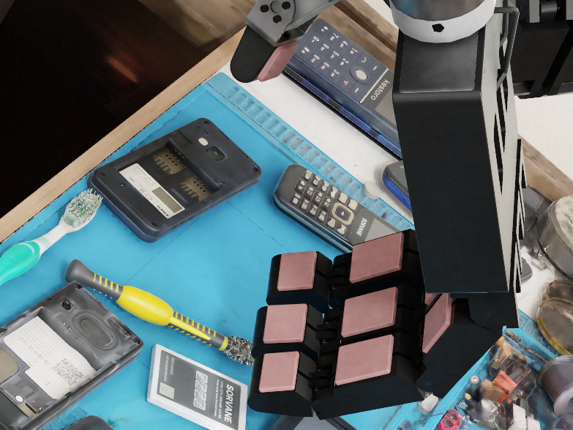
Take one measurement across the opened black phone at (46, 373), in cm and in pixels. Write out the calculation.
Actual size ≈ 5.2 cm
Edge pixels: (8, 322), (71, 407)
Size in pixels = √((71 − 8)² + (407 − 322)²) = 106 px
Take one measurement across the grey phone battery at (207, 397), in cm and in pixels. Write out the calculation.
Actual size ≈ 5.6 cm
Edge pixels: (150, 371), (245, 415)
Size in pixels = √((245 − 150)² + (415 − 371)²) = 105 px
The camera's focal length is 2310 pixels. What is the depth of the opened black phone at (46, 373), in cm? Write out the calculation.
Depth = focal length × actual size ÷ size in pixels = 2310 × 5.2 ÷ 106 = 113.3 cm
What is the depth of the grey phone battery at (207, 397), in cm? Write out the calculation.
Depth = focal length × actual size ÷ size in pixels = 2310 × 5.6 ÷ 105 = 123.2 cm
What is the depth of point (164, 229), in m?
1.256
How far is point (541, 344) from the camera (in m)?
1.376
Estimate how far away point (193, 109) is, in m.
1.377
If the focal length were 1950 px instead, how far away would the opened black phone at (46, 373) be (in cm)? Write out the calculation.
Depth = focal length × actual size ÷ size in pixels = 1950 × 5.2 ÷ 106 = 95.7 cm
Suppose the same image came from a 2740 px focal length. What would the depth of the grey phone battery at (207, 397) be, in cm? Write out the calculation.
Depth = focal length × actual size ÷ size in pixels = 2740 × 5.6 ÷ 105 = 146.1 cm
